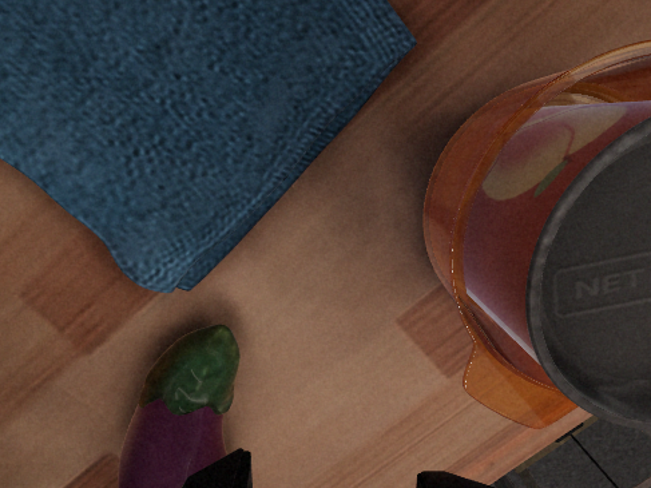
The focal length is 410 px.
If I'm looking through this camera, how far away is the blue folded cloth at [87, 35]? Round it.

The blue folded cloth at [87, 35] sits about 10 cm away.

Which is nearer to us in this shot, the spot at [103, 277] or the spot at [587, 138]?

The spot at [587, 138] is closer.

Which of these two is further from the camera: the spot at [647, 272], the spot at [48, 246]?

The more distant is the spot at [48, 246].

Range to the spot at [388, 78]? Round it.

Roughly 12 cm.

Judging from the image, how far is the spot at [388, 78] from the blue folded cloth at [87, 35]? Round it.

Straight line: 8 cm.

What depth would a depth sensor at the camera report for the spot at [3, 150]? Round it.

11 cm or so.

